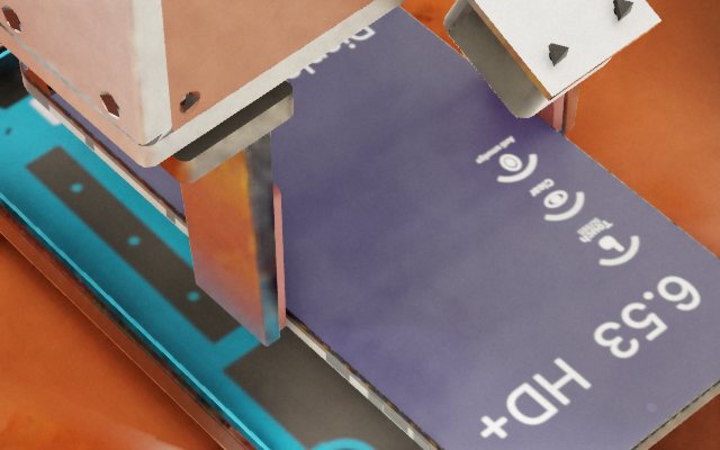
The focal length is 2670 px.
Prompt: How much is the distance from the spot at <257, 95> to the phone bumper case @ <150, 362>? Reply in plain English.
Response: Measured in 3D, the distance from the spot at <257, 95> to the phone bumper case @ <150, 362> is 11.6 cm.

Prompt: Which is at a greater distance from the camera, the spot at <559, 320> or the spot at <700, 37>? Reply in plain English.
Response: Between the spot at <559, 320> and the spot at <700, 37>, the object deeper in the scene is the spot at <700, 37>.

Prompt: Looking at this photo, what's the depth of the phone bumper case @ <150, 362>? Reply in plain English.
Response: The picture puts the phone bumper case @ <150, 362> at a depth of 55.7 cm.

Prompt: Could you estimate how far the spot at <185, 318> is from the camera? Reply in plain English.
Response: The range from the camera to the spot at <185, 318> is 57.1 cm.

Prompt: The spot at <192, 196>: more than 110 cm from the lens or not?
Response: no

